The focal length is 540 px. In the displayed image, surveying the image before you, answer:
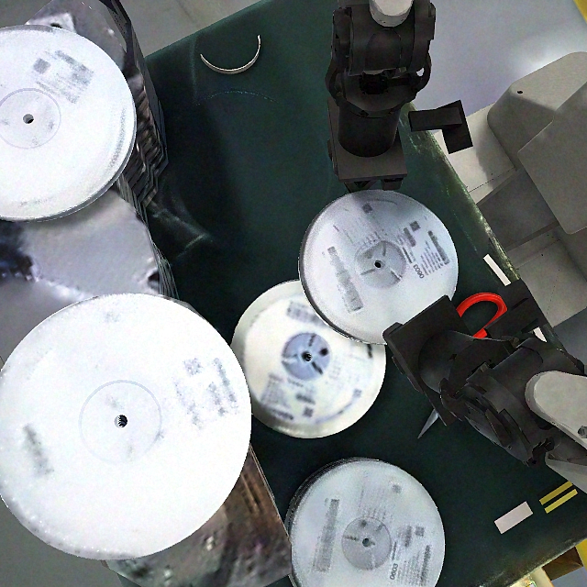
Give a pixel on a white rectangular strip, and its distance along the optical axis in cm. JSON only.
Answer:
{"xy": [515, 513], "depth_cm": 62.6}

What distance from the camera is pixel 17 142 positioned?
454 mm

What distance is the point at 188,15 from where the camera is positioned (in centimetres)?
148.1

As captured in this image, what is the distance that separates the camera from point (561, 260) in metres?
1.175

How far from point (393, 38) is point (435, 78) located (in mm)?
1222

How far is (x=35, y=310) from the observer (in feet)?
1.489

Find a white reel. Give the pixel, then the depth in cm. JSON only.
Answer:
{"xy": [407, 292], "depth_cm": 58.7}

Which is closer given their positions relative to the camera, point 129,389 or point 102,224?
point 129,389

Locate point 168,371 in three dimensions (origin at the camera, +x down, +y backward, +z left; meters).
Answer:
(0.054, -0.372, 0.087)

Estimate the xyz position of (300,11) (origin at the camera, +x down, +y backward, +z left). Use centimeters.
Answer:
(-37.6, -71.4, -0.9)

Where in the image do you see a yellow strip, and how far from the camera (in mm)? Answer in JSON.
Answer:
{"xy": [556, 486], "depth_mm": 634}

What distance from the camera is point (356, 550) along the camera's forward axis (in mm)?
589

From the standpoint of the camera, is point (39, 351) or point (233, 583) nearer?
point (39, 351)

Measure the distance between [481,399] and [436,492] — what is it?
1.042 feet

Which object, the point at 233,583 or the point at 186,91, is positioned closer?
the point at 233,583

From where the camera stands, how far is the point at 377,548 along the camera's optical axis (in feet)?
1.938

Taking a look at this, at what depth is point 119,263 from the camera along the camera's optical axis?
46.5 centimetres

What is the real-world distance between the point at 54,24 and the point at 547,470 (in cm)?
71.3

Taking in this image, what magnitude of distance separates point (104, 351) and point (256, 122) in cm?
41.5

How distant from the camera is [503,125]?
3.821 ft
